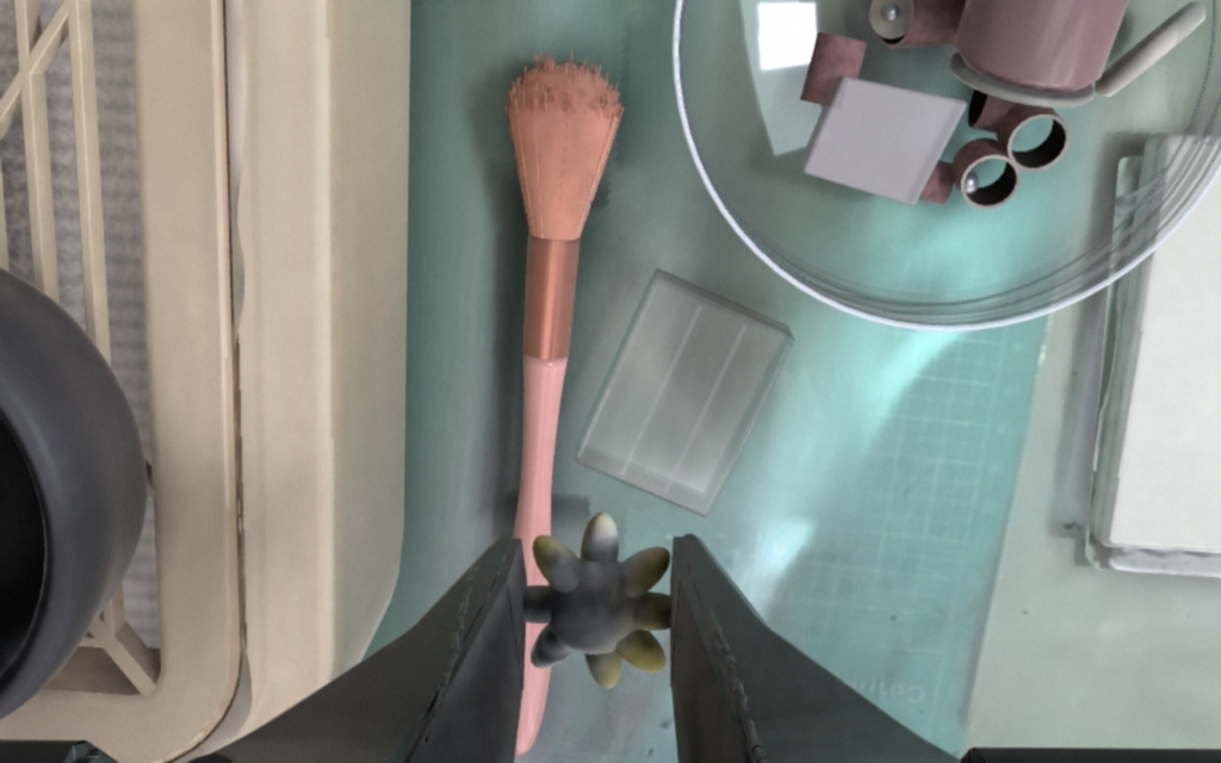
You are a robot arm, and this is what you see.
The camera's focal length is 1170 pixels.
Give your best guess for how wide the small clear plastic case is. Roughly is fine.

~0.04m

What depth would a depth sensor at the camera report for the pink soft brush? Roughly is fine.

~0.27m

How far away does the grey flower-like ornament sit from the point where this was shot? Roughly is fine.

~0.14m

How far away from the viewer does the small clear plastic case sit? Roughly is fine.

~0.29m

